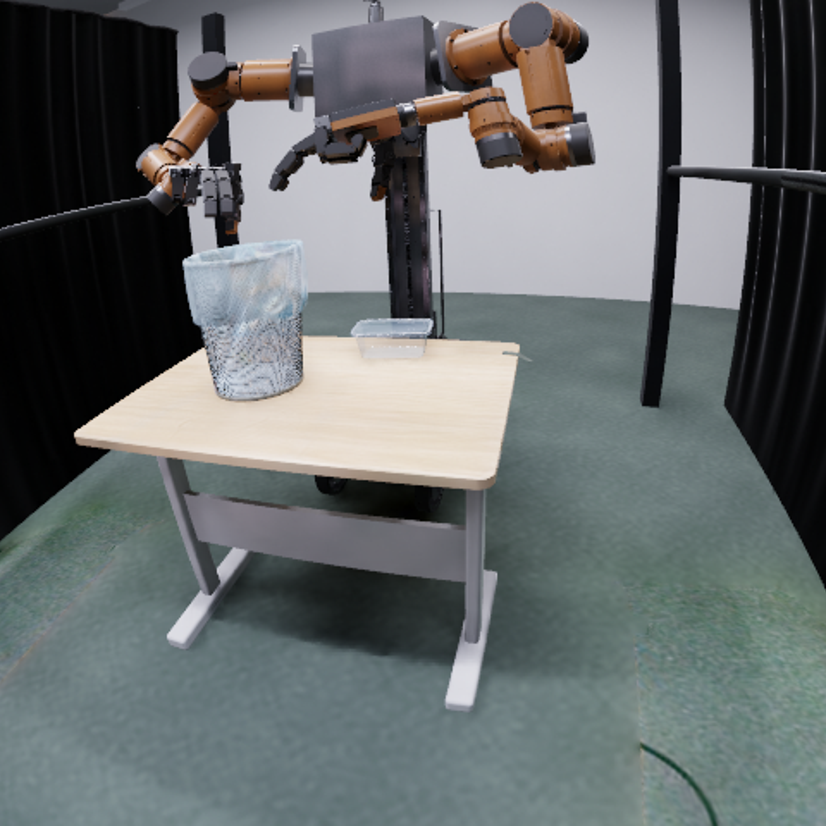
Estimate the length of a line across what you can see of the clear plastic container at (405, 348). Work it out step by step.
True span ≈ 14.4 cm
Opposite edges: (358, 346), (424, 346)
Span in pixels = 424 − 358 = 66 px
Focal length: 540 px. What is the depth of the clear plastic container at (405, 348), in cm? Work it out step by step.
Distance = focal length × true span ÷ span in pixels = 540 × 14.4 ÷ 66 = 117.8 cm
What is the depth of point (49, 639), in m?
1.131
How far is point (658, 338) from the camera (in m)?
2.182
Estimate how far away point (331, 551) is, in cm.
114.5
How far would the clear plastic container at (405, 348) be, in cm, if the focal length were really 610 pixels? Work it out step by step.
Distance = focal length × true span ÷ span in pixels = 610 × 14.4 ÷ 66 = 133.1 cm
